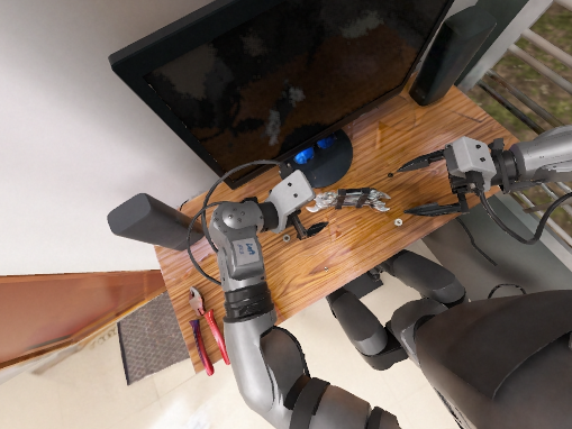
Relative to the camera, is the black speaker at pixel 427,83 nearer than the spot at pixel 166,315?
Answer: yep
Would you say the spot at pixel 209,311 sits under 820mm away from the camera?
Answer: yep
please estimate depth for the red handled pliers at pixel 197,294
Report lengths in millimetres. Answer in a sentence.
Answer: The red handled pliers at pixel 197,294 sit about 436mm away.
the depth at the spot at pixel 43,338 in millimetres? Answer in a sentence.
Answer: The depth is 954mm.
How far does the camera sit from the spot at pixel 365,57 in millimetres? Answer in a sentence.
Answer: It's 306mm away.
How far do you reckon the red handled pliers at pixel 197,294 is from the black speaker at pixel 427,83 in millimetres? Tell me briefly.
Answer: 758mm
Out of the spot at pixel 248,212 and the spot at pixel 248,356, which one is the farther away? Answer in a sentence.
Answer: I'd go with the spot at pixel 248,212.
